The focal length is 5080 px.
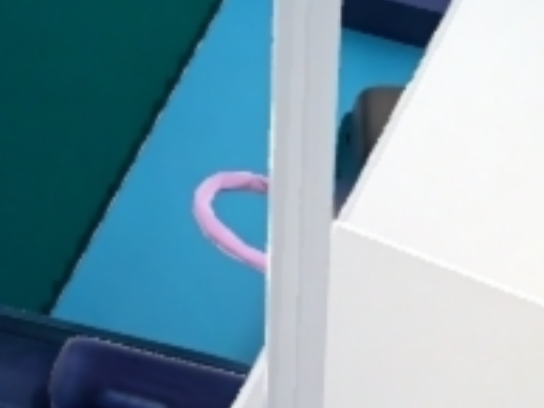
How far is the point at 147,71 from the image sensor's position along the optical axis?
2300 millimetres

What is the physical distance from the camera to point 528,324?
807mm

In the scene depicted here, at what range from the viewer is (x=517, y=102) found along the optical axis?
83.3cm

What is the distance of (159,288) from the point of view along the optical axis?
2.163m

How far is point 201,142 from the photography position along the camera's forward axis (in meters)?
2.202

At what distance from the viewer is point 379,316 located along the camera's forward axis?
807mm

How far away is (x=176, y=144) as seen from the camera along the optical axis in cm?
220.1

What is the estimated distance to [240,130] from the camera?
2.205 m

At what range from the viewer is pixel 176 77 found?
90.50 inches
